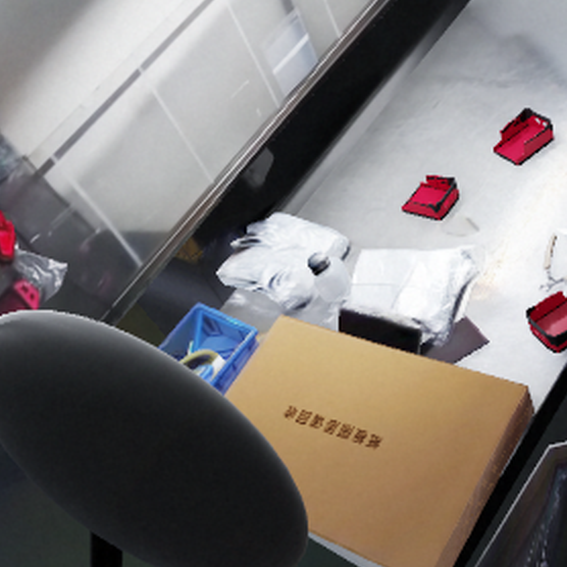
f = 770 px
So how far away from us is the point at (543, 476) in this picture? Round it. 107 cm
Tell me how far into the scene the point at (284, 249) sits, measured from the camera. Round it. 153 cm
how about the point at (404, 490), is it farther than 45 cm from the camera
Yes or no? yes
